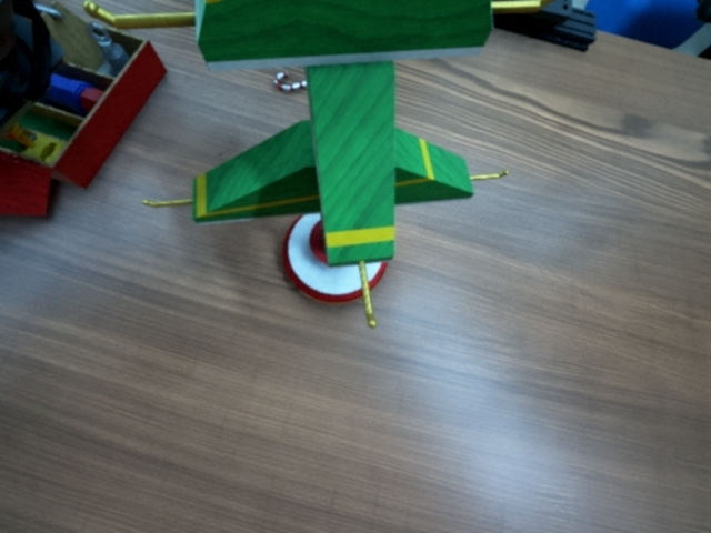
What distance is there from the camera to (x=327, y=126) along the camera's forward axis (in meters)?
0.092

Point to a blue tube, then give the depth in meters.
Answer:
(70,93), 0.304 meters

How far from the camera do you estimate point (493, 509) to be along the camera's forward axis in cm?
26.2

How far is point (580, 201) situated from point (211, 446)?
498 millimetres

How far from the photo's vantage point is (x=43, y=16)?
28.7cm

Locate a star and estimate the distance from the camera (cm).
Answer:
(14, 131), 25.5 cm

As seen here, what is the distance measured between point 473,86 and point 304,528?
0.551m

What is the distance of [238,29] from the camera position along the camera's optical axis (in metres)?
0.072

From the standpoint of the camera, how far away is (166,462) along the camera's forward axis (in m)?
0.252

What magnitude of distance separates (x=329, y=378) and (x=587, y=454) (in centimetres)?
26.7

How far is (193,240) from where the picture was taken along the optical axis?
1.015 feet

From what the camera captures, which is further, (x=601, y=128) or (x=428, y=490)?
(x=601, y=128)

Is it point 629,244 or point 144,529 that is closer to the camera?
point 144,529

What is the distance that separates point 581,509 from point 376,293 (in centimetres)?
27.9

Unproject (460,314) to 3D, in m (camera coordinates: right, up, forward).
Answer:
(0.115, -0.053, 0.310)

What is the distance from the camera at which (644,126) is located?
40.7 centimetres

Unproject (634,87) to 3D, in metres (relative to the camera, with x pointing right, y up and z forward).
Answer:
(0.421, 0.270, 0.427)

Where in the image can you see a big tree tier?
[230, 193]

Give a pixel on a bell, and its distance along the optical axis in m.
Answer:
[112, 53], 0.324 m

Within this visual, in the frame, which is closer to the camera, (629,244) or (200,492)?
(200,492)

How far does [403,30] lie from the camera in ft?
0.263
